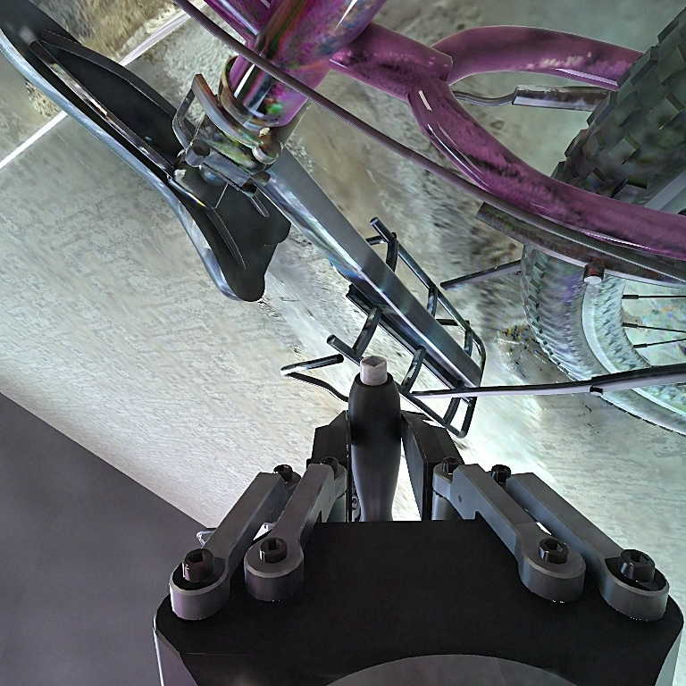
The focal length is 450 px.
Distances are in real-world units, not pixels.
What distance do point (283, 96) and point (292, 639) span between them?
9.65 inches

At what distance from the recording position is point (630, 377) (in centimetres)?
30.0

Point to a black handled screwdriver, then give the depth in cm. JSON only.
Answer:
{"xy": [370, 454], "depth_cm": 17.9}

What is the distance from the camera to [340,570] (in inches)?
3.52

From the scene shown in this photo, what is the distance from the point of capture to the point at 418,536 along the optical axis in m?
0.10

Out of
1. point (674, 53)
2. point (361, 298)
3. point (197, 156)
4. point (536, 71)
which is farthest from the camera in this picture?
point (361, 298)

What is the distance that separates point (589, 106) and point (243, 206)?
282 mm

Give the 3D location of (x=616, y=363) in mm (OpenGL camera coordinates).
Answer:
(247, -18, -407)

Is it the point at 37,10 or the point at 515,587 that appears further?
the point at 37,10

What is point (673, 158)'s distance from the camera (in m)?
0.19

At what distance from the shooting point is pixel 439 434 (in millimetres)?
155

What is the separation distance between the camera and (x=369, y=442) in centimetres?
17.7

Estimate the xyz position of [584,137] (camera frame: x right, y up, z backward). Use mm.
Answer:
(119, 101, -222)

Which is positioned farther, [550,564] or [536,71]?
[536,71]

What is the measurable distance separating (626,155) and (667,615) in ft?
0.62

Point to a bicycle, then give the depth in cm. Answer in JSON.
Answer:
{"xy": [237, 144], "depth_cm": 28.3}

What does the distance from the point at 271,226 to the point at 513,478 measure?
15.29 inches

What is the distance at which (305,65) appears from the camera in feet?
0.71

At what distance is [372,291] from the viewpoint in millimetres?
413
